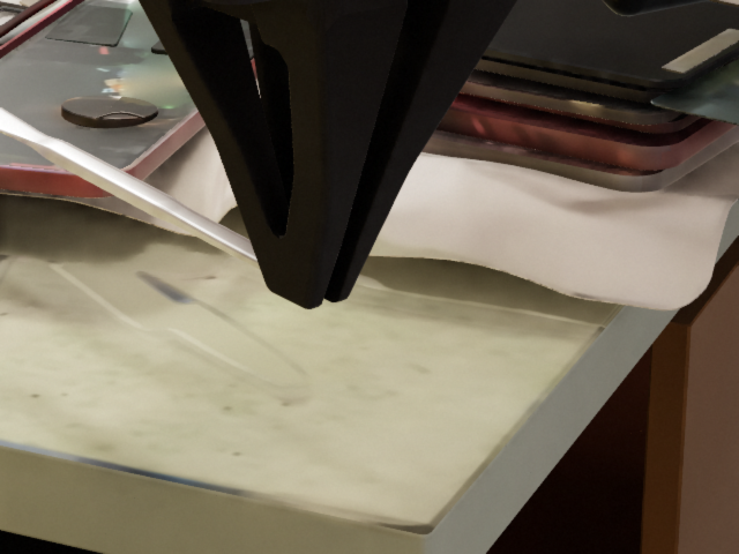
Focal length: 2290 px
What's the depth of the spot at (335, 52) in this frame? Answer in a sentence.
I'd say 16.1 inches.
how much deeper in the frame is the spot at (535, 109) than the spot at (249, 12)
Tell me briefly.
Around 6.5 inches deeper.
How far is the spot at (37, 343) from where the picture was taken? Tell me briefly.
Approximately 21.6 inches.
Between the spot at (253, 169) and the spot at (37, 343), how far is it? Tell me briefly.
4.5 inches
What is the depth value of the spot at (253, 169)? Tell me briefly.
17.9 inches.
In this picture, how far from the camera is the spot at (143, 316)? Tell me briefly.
Somewhere near 22.1 inches.
